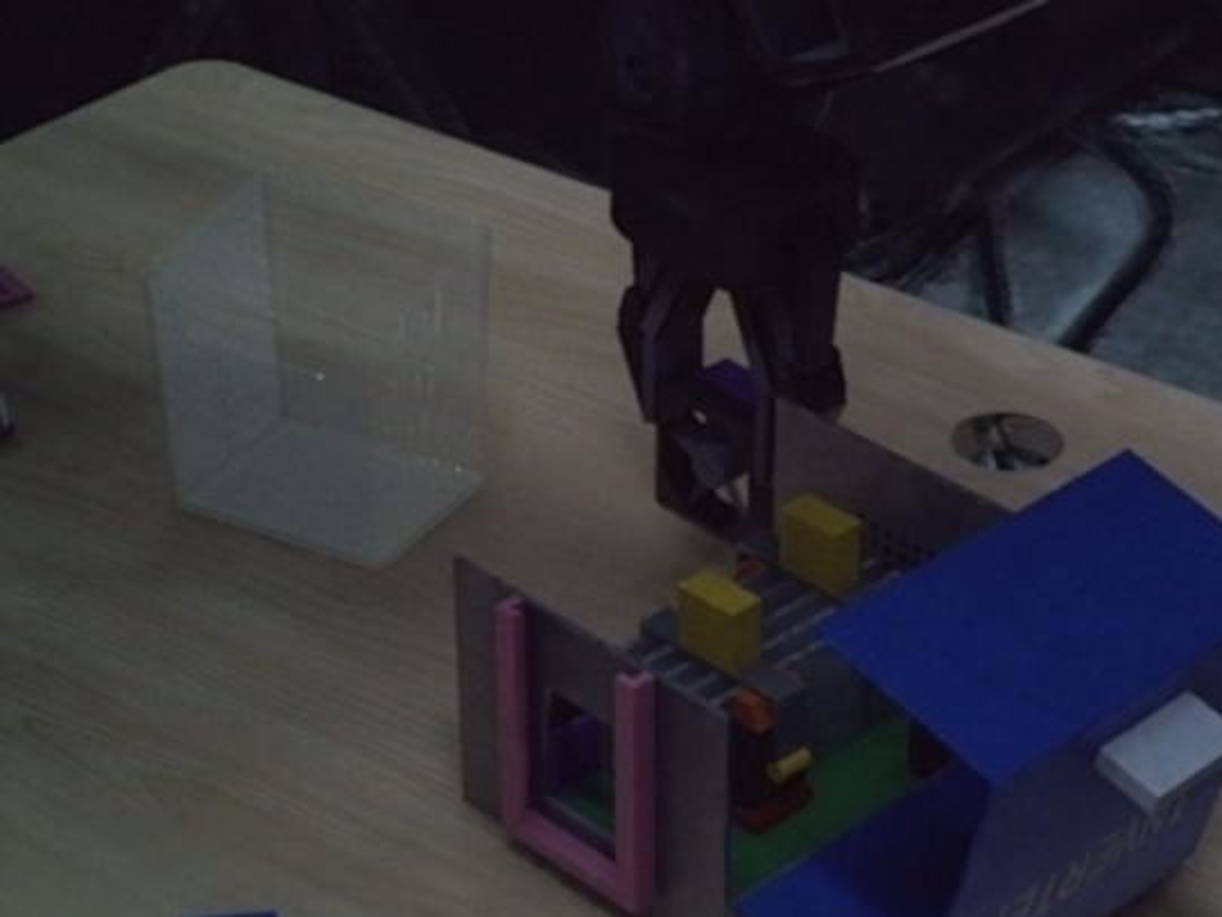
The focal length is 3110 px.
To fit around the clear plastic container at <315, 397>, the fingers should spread 13cm.
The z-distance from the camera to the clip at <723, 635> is 104cm.
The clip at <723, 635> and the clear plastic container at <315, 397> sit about 23cm from each other.
